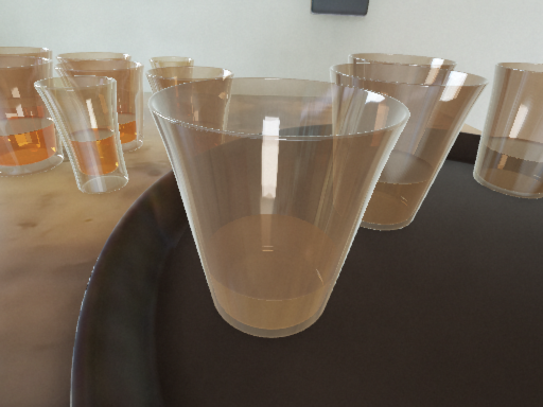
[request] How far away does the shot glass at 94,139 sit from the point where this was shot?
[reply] The camera sees the shot glass at 94,139 at a depth of 194 mm.
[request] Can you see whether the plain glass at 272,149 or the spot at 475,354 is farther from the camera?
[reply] Between the plain glass at 272,149 and the spot at 475,354, the one lying at greater depth is the spot at 475,354.
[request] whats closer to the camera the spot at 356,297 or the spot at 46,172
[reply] Looking at the spot at 356,297 and the spot at 46,172, what sits nearer the lens is the spot at 356,297.
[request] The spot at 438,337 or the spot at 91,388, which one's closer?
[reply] Of the two, the spot at 91,388 and the spot at 438,337, the one nearest the camera is the spot at 91,388.
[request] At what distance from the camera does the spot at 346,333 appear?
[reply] In camera coordinates, the spot at 346,333 has a depth of 122 mm.
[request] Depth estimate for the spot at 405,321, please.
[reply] From the viewpoint of this photo, the spot at 405,321 is 128 mm away.
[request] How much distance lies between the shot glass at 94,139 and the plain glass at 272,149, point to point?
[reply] The vector from the shot glass at 94,139 to the plain glass at 272,149 has a length of 173 mm.
